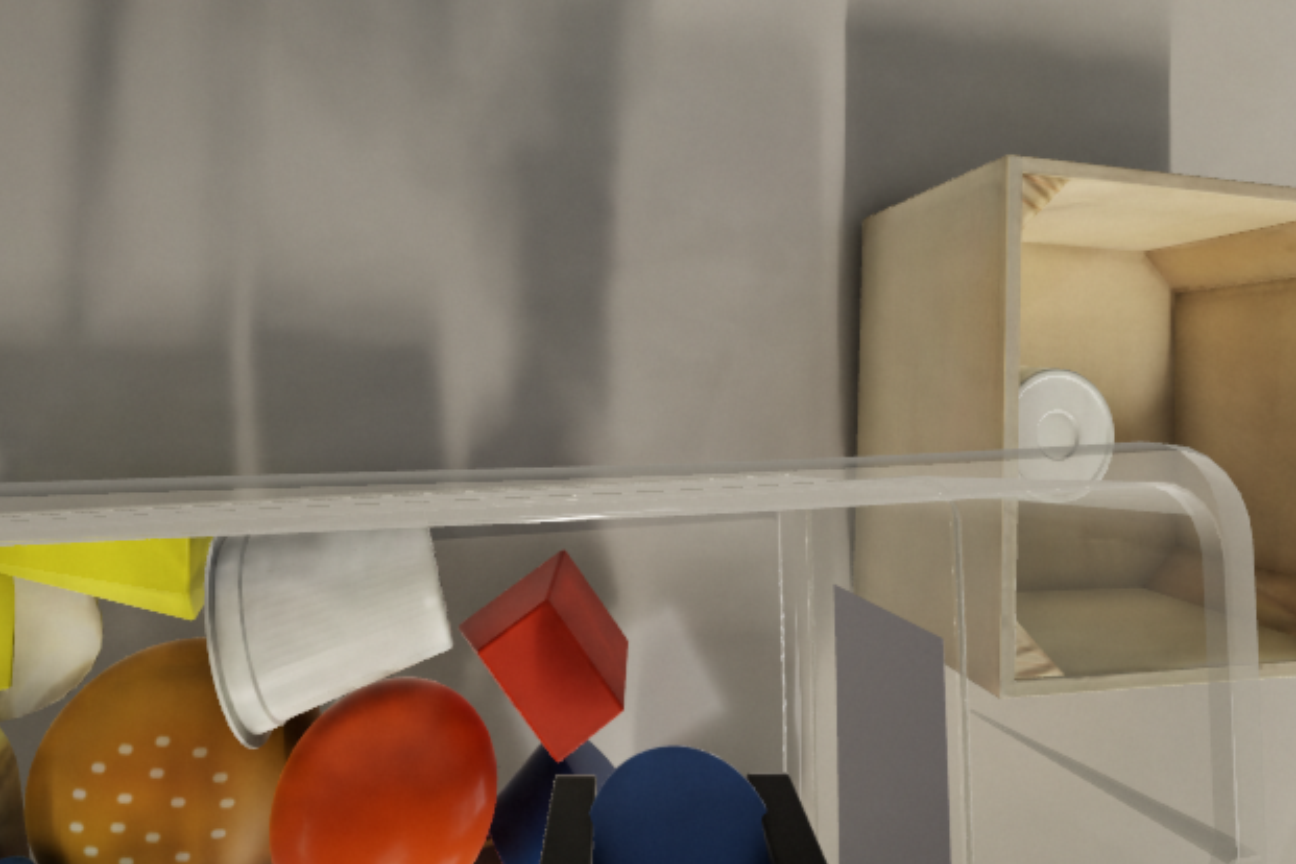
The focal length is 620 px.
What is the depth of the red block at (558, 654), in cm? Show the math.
Physical size ≈ 4.4 cm
Edge pixels: (509, 586), (608, 724)
Size in pixels = √((608 - 509)² + (724 - 586)²) = 170 px
Depth = focal length × physical size / size in pixels = 620 × 4.4 / 170 = 16.0 cm
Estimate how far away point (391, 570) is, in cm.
14.1
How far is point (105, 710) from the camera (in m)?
0.150
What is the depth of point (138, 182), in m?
0.174
